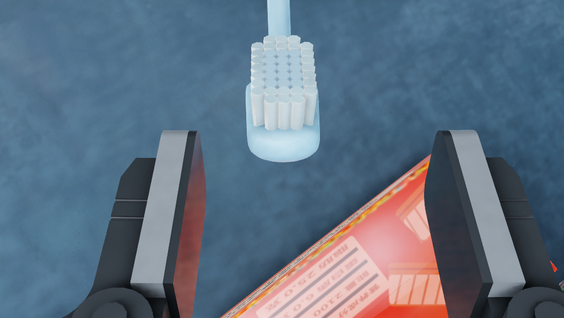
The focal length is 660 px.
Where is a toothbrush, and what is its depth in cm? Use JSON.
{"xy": [270, 131], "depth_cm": 13.3}
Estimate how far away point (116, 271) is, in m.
0.108
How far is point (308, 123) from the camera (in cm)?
13.5
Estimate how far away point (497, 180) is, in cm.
12.2
